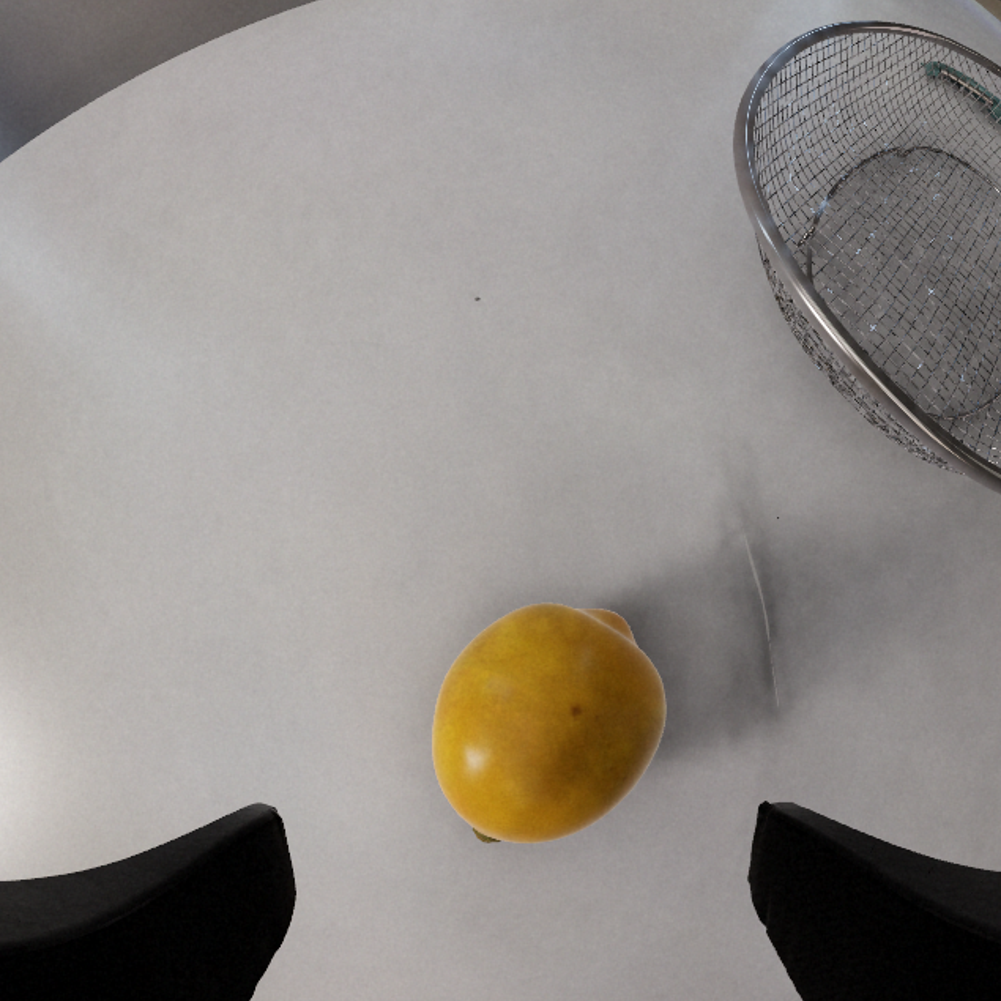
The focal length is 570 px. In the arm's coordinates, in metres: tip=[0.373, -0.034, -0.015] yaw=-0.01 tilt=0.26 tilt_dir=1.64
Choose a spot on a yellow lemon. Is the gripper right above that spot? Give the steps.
Yellow lemon: pixel (525, 727)
Spot straight below the gripper: (526, 820)
Error right in the picture ≈ 0.000 m
Error up in the picture ≈ 0.023 m
Picture right, in the arm's axes = (cos(yaw), sin(yaw)) = (cos(-0.01), sin(-0.01)) = (1.000, -0.010)
Picture up, in the arm's axes = (-sin(yaw), cos(yaw)) = (0.010, 1.000)
Move = error right × picture right + error up × picture up = 0.000 × (1.000, -0.010) + 0.023 × (0.010, 1.000) = (0.000, 0.023) m
Goal = tip + move = (0.373, -0.034) + (0.000, 0.023) = (0.373, -0.011) m
Distance to move = √(0.000² + 0.023²) = 0.023 m
Lined up (within 0.02 m)? 0.023 ≥ 0.02, so no
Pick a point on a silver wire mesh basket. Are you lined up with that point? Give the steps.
Silver wire mesh basket: pixel (915, 424)
Spot straight below the gripper: (526, 820)
Error right in the picture ≈ 0.099 m
Error up in the picture ≈ 0.089 m
Picture right, in the arm's axes = (cos(yaw), sin(yaw)) = (cos(-0.01), sin(-0.01)) = (1.000, -0.010)
Picture up, in the arm's axes = (-sin(yaw), cos(yaw)) = (0.010, 1.000)
Move = error right × picture right + error up × picture up = 0.099 × (1.000, -0.010) + 0.089 × (0.010, 1.000) = (0.100, 0.088) m
Goal = tip + move = (0.373, -0.034) + (0.100, 0.088) = (0.473, 0.054) m
Distance to move = √(0.100² + 0.088²) = 0.133 m
Lined up (within 0.02 m)? 0.133 ≥ 0.02, so no
